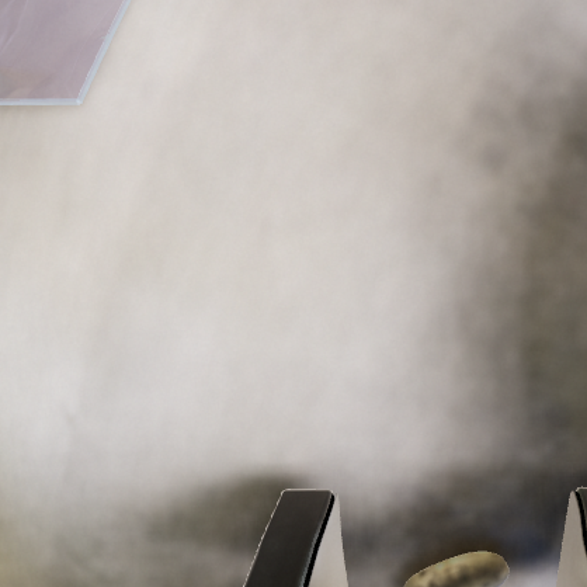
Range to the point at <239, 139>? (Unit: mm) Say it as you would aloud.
sixty-nine millimetres
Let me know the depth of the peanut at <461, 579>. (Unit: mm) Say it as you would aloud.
seventy-three millimetres
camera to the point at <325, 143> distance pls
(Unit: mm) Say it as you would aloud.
sixty-six millimetres
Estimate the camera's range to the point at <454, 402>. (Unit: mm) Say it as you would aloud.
seventy-one millimetres
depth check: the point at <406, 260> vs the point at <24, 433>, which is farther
the point at <24, 433>
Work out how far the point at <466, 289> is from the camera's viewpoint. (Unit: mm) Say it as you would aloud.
sixty-six millimetres
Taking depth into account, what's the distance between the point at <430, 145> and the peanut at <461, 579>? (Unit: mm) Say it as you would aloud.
sixty-two millimetres
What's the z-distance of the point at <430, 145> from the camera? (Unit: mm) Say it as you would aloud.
sixty-three millimetres
